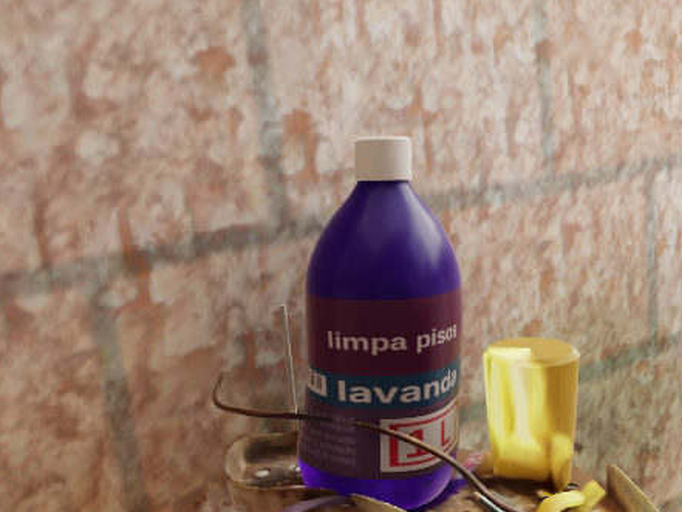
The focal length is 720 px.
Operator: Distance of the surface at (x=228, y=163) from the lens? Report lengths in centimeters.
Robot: 53.1 cm
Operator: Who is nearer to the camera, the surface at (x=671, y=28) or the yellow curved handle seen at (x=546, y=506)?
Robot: The yellow curved handle seen at (x=546, y=506)
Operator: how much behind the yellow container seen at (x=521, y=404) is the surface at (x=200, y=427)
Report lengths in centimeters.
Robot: 7.8 cm
